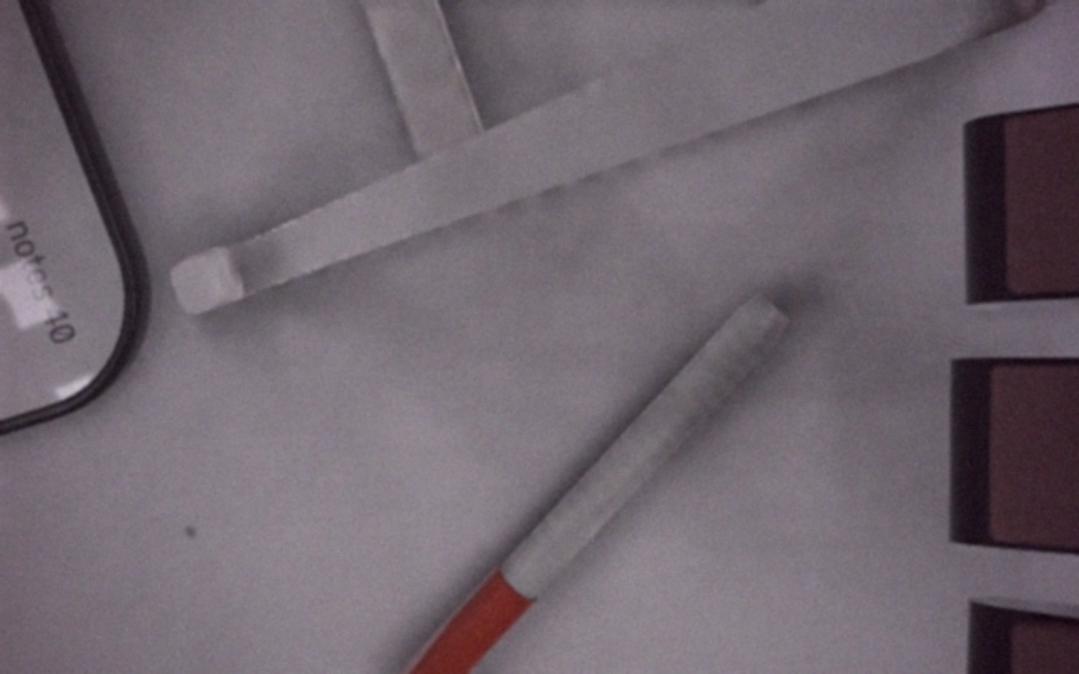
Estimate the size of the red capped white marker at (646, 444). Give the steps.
Physical size ≈ 8.1 cm
Edges: (513, 588), (774, 306)
Size in the image = √((774 − 513)² + (588 − 306)²) = 384 px
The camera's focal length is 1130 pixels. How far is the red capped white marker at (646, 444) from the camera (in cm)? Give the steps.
Distance from the camera = focal length × physical size / size in the image = 1130 × 8.1 / 384 = 23.8 cm
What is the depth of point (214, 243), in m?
0.249
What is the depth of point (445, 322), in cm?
24.7
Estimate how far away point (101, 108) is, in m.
0.246
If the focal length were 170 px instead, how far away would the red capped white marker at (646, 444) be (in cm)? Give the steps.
Distance from the camera = focal length × physical size / size in the image = 170 × 8.1 / 384 = 3.6 cm
